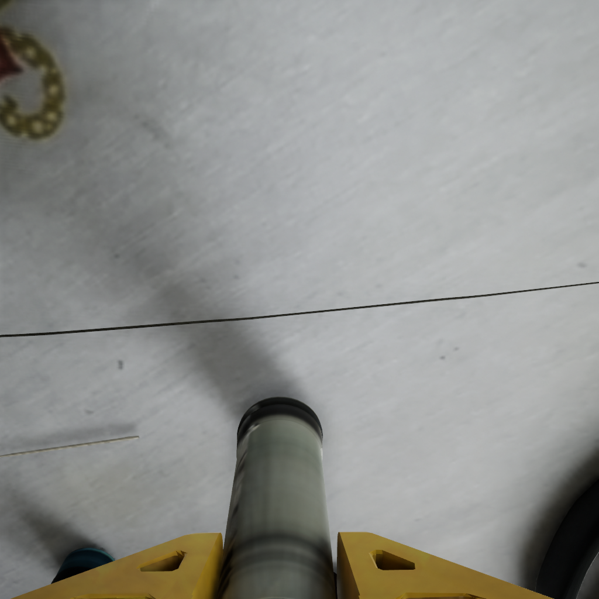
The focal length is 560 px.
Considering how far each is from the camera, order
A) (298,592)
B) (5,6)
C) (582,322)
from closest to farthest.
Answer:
(298,592), (5,6), (582,322)

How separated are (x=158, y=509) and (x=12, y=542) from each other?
0.132 feet

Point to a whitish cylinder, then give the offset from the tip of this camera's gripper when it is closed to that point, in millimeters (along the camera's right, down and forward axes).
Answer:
[269,553], offset (-1, -5, -8)

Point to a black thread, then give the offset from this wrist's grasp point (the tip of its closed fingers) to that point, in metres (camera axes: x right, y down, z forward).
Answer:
(242, 318), offset (-0.006, -0.039, 0.003)

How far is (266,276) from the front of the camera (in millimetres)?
123

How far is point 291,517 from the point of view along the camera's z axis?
8.9cm

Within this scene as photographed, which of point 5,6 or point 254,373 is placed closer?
point 5,6

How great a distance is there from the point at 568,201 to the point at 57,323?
0.115m

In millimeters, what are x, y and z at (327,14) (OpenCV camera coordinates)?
(5, -54, 106)

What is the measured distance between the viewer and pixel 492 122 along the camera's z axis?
0.113 metres

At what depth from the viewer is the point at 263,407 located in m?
0.121

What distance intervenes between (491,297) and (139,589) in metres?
0.092

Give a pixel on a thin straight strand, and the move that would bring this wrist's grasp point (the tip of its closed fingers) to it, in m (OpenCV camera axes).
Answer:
(89, 444), offset (-0.047, -0.007, 0.043)

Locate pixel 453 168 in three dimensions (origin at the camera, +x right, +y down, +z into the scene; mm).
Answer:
(32, -27, 116)

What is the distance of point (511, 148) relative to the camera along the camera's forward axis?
0.376ft

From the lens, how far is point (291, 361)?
0.130m

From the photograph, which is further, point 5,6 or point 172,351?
point 172,351

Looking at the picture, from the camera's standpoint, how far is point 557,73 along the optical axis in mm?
110

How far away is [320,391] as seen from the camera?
0.435ft

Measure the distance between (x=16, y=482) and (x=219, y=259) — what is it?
0.078 metres
